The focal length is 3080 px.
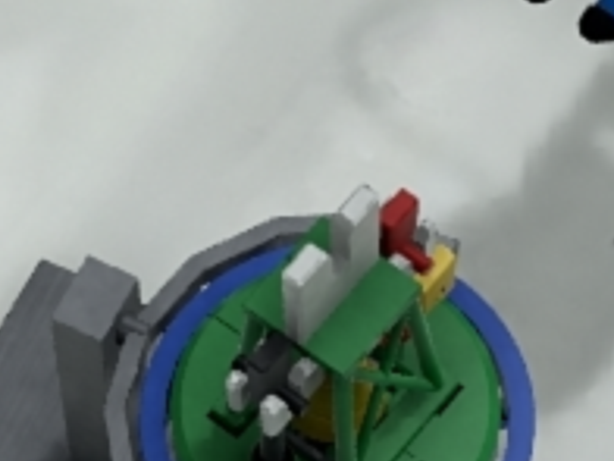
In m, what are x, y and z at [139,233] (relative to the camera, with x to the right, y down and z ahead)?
(-0.054, 0.001, 0.985)

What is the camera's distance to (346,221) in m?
0.736

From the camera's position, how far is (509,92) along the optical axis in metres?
1.012

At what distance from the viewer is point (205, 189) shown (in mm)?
993

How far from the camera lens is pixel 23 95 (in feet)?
3.315

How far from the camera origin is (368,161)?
3.277 ft

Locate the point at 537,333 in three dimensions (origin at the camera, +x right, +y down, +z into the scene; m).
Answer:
(0.072, 0.032, 0.968)

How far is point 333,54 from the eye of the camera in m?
1.019

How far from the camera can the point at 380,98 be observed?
1.011 metres

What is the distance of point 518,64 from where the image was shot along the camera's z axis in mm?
1017
